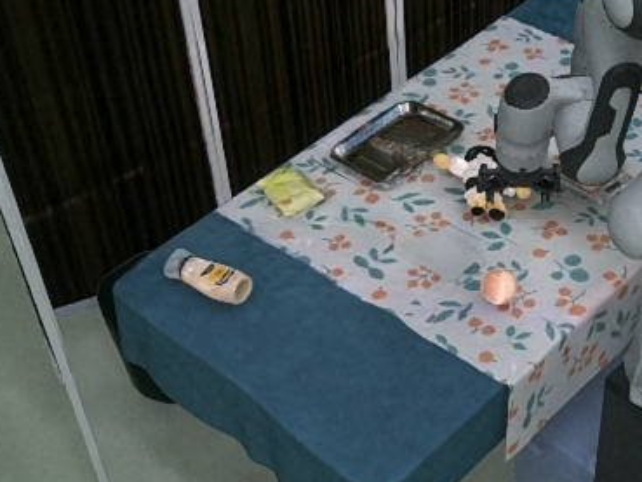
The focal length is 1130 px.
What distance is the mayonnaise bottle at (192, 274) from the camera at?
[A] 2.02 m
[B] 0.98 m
A
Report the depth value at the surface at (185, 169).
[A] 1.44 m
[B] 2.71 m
B
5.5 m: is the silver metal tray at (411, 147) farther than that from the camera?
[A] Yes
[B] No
B
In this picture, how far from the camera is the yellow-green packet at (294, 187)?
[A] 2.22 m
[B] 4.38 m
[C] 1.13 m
A
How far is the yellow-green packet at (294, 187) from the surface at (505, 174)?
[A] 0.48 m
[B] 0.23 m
A
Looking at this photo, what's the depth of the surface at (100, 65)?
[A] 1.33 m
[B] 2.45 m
B
